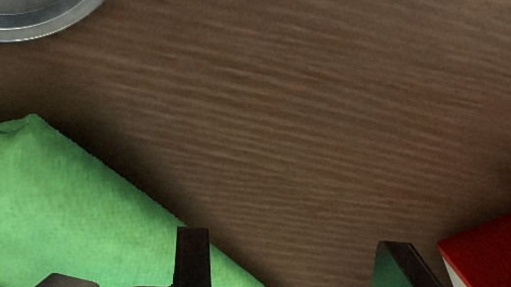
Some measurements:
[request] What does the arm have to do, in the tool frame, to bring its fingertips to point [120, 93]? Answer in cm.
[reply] left 5.0; up 2.2; forward 9.5
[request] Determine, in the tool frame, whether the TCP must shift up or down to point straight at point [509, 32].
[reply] up
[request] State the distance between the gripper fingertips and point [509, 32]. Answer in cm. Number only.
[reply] 14.3
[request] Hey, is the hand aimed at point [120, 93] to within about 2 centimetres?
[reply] no
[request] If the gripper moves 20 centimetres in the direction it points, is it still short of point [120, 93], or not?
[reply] no
